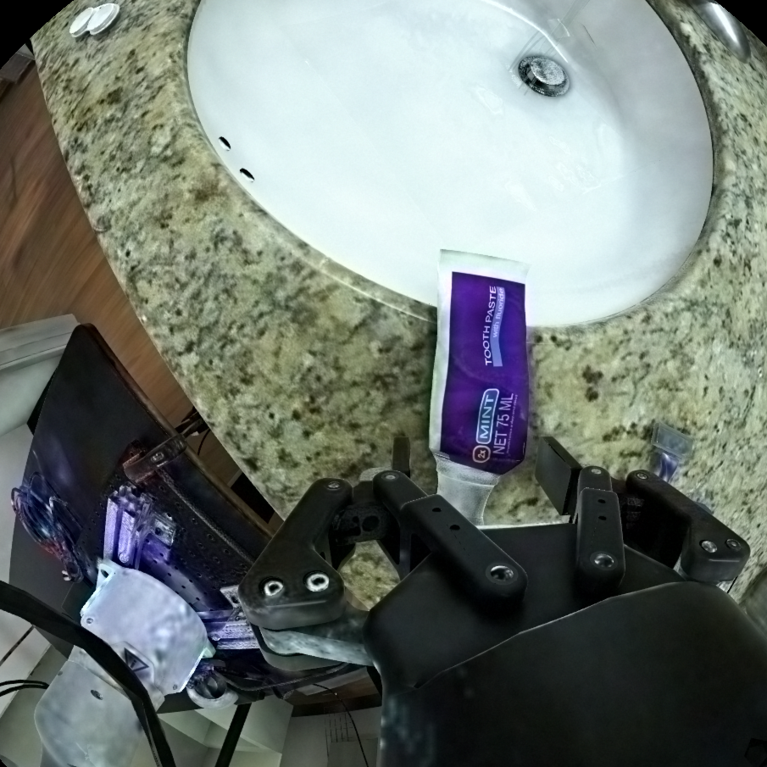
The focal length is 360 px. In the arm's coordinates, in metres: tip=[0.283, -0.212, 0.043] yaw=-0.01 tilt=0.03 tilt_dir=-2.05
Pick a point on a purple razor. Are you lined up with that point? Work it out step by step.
Purple razor: at (684, 449)
Where the gripper would land: (468, 439)
Error right in the image ~ 0.154 m
Error up in the image ~ -0.011 m
Image right, in the arm's axes = (cos(yaw), sin(yaw)) = (cos(-0.01), sin(-0.01)) = (1.000, -0.010)
Image up, in the arm's axes = (-sin(yaw), cos(yaw)) = (0.010, 1.000)
Move = error right * image right + error up * image up = 0.154 * (1.000, -0.010) + (-0.011) * (0.010, 1.000) = (0.154, -0.013) m
Target = tip + move = (0.283, -0.212) + (0.154, -0.013) = (0.437, -0.225) m
Distance to move = sqrt(0.154**2 + (-0.013)**2) = 0.155 m
Lined up (within 0.02 m)? 0.155 >= 0.02, so no
